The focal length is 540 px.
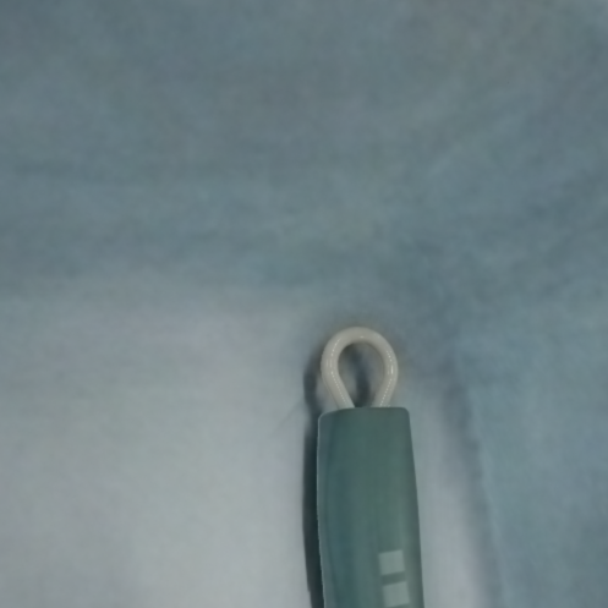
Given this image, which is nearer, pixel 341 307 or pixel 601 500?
pixel 601 500

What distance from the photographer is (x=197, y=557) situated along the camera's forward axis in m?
0.074

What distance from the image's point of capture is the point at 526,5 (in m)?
0.046

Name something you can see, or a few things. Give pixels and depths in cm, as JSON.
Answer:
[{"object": "spatula", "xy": [363, 449], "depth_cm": 7.4}]

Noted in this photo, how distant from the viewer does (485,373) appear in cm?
8.7

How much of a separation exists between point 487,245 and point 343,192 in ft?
0.070

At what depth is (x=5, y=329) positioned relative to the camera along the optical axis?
71mm

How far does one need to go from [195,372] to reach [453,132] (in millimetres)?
47

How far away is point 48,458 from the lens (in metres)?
0.073

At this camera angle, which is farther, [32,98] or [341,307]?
[341,307]

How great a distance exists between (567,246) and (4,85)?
0.058 meters

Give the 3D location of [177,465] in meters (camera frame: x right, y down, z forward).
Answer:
(-0.018, 0.024, 0.078)

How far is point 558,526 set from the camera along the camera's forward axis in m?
0.071

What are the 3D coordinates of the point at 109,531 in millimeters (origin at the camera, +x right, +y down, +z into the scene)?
(-26, 31, 72)

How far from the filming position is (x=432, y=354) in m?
0.095

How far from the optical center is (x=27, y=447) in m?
0.073

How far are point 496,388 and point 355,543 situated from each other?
3.5 cm
